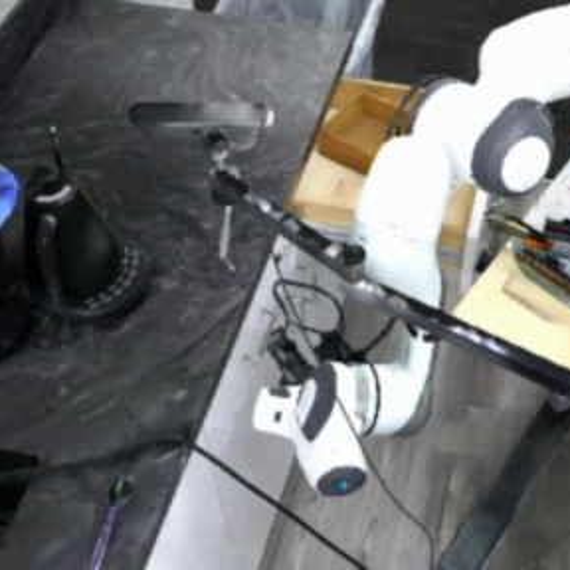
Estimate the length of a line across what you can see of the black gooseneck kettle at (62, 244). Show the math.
True span ≈ 13.4 cm
Opposite edges: (24, 259), (110, 226)
Apparent span = √((110 − 24)² + (259 − 226)²) = 92 px
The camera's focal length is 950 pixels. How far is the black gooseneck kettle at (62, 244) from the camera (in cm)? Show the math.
Distance = focal length × true span ÷ apparent span = 950 × 13.4 ÷ 92 = 138.4 cm
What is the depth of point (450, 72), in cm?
323.3
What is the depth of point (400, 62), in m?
3.272
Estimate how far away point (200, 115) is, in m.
1.122
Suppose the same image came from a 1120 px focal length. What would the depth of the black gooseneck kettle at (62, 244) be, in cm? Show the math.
Distance = focal length × true span ÷ apparent span = 1120 × 13.4 ÷ 92 = 163.1 cm
